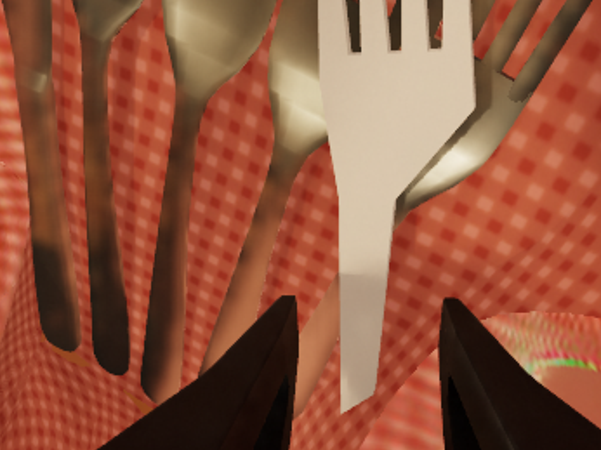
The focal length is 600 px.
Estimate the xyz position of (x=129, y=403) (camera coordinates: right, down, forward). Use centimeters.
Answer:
(-5.7, 6.1, 21.7)

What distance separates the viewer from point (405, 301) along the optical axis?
140 millimetres

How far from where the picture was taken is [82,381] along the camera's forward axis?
0.690ft

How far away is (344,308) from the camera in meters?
0.13

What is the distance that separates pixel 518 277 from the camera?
0.373ft

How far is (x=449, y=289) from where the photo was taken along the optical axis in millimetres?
132

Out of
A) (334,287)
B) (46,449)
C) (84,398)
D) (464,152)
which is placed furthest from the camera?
(84,398)

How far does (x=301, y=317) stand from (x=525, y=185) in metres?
0.07

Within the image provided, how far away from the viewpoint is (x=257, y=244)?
13.9 cm

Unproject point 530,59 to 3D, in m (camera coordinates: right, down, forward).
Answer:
(0.038, -0.028, 0.094)

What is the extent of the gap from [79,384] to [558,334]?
0.16 metres

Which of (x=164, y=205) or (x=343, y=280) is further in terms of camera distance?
(x=164, y=205)

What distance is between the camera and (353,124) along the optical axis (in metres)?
0.10

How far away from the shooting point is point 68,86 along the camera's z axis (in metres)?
0.15

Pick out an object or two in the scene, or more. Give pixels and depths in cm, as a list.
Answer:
- white fork (367, 91): 9.9 cm
- steel fork (490, 112): 10.2 cm

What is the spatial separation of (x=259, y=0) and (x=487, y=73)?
0.146 ft

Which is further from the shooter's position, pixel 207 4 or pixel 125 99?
pixel 125 99

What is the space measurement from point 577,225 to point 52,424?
154mm
